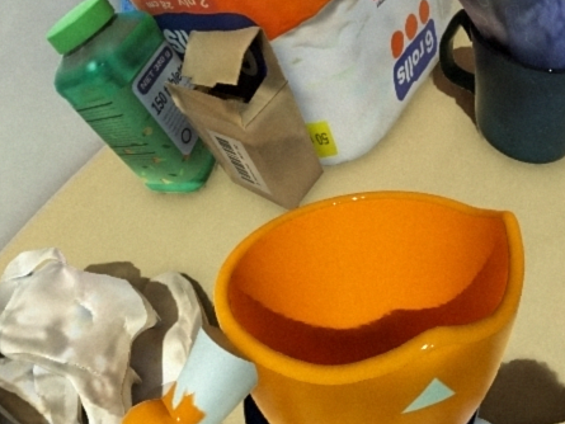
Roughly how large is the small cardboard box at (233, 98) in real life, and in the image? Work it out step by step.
Physical span ≈ 14.9 cm
Edges: (202, 31), (286, 209)
Span in pixels = sqrt((286 - 202)^2 + (209 - 31)^2) = 197 px
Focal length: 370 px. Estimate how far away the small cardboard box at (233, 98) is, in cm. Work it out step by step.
Depth = focal length * physical span / span in pixels = 370 * 14.9 / 197 = 28.0 cm
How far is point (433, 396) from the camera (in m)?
0.061
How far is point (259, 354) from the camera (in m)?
0.074
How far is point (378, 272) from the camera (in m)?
0.139
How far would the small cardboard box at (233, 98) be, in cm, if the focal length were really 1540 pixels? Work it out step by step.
Depth = focal length * physical span / span in pixels = 1540 * 14.9 / 197 = 116.5 cm
